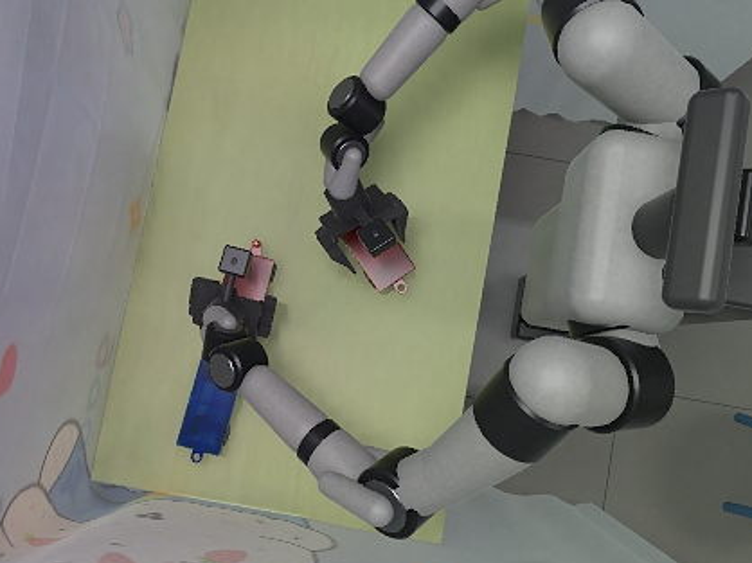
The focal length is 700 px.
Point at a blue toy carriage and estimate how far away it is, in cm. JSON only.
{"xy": [205, 416], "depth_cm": 114.6}
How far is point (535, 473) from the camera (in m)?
1.906
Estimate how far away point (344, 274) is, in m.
1.210
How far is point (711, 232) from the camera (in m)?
0.530
